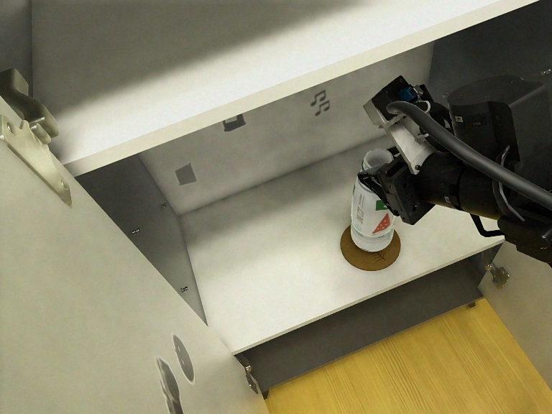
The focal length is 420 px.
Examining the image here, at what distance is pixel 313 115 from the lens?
0.731 m

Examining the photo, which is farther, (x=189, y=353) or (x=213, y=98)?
(x=189, y=353)

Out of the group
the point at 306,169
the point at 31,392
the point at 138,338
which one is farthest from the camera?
the point at 306,169

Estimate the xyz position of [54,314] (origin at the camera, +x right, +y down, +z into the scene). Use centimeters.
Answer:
(-9.5, 4.6, 18.1)

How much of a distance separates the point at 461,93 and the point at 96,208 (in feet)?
1.016

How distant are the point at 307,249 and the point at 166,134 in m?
0.463

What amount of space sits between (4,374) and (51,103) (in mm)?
247

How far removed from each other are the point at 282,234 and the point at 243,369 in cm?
23.4

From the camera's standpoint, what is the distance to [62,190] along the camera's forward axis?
249mm

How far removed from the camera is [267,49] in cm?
31.7

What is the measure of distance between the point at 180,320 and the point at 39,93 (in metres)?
0.234

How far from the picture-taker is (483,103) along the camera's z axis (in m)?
0.327

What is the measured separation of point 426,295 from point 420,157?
1.612ft

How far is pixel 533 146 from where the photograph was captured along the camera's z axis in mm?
327

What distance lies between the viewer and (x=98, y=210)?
12.12 inches

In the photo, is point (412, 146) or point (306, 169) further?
point (306, 169)

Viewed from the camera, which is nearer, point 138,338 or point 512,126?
point 138,338

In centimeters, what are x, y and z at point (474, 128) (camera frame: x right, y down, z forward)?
(16.1, -6.4, 34.1)

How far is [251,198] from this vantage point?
2.632ft

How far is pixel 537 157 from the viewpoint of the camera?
332 millimetres

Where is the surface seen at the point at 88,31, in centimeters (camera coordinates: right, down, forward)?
(-16.7, -15.7, 37.5)

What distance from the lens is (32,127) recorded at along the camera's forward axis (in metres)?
0.243

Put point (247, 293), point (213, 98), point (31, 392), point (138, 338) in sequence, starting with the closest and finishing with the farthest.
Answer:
point (31, 392)
point (138, 338)
point (213, 98)
point (247, 293)
